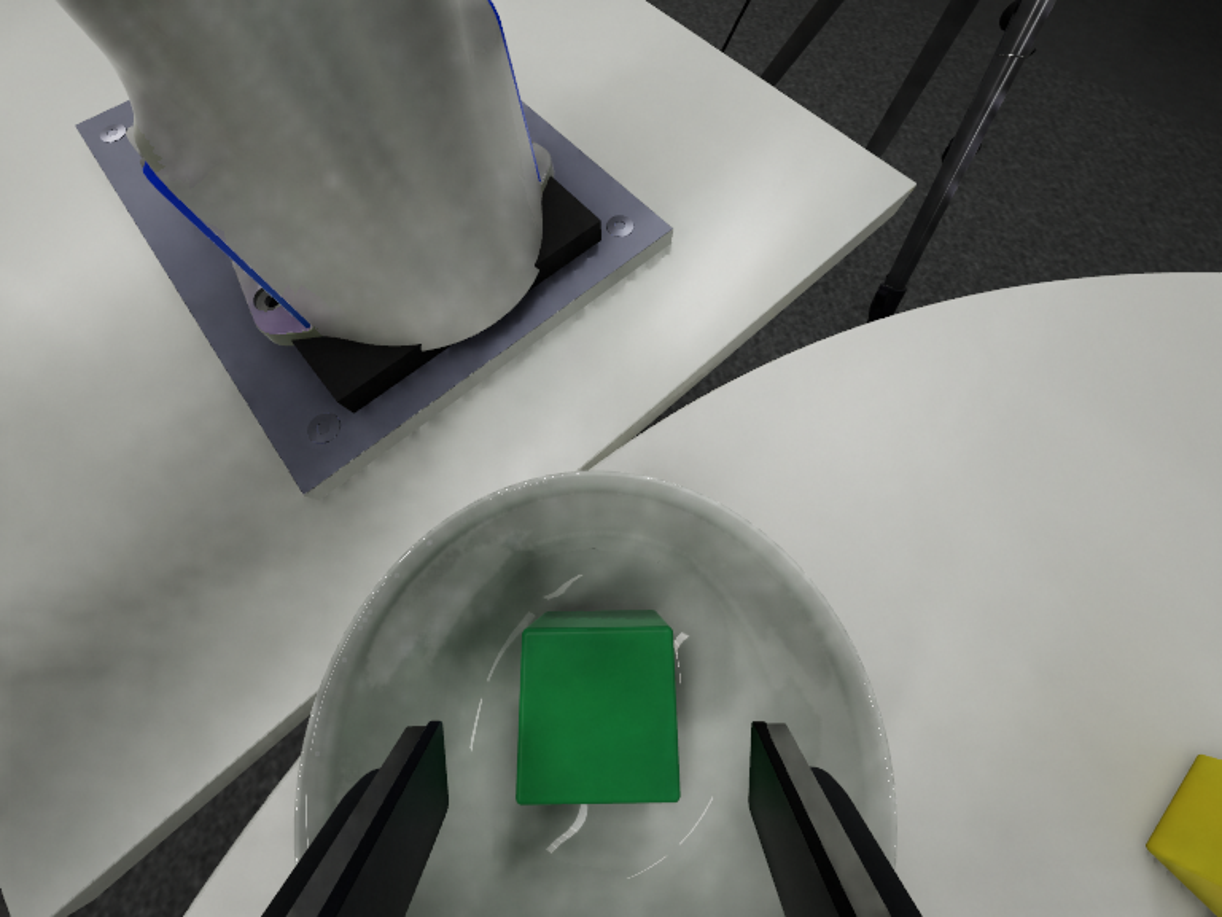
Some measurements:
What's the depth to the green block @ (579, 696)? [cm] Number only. 12.8
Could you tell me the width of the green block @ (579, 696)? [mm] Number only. 49
